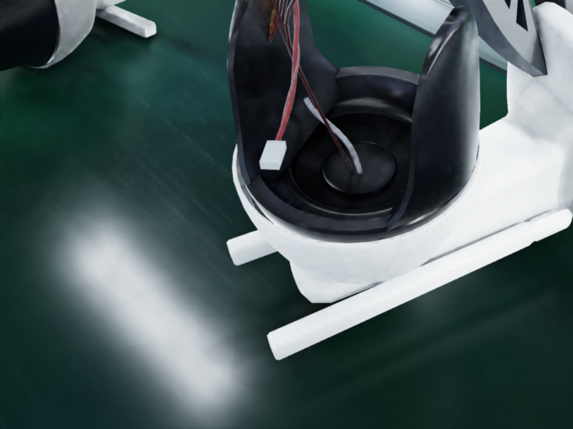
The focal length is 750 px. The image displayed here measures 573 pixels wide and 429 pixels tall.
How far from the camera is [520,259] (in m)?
0.34

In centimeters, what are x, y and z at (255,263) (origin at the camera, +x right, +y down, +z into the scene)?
(-1.5, 2.3, 35.5)

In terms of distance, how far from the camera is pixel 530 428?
0.28 metres

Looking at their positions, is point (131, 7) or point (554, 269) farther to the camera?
point (131, 7)

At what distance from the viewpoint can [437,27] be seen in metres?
0.45

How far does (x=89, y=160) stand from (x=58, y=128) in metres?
0.04

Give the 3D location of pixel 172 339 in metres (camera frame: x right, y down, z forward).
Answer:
(-0.051, 0.056, 0.333)

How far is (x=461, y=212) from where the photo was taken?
10.02 inches

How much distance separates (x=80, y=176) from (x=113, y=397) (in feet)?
0.47

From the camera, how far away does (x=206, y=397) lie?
1.022 ft

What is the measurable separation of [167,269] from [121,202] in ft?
0.18

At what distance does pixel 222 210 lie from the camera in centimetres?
38.1

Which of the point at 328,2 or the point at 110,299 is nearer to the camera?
the point at 110,299

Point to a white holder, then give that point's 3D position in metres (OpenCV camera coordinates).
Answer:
(520, 165), at (0.092, -0.019, 0.294)

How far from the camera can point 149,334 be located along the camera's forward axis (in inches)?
13.24

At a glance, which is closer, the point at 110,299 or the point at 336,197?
the point at 336,197

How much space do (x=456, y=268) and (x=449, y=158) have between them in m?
0.08

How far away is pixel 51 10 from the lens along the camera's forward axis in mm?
431
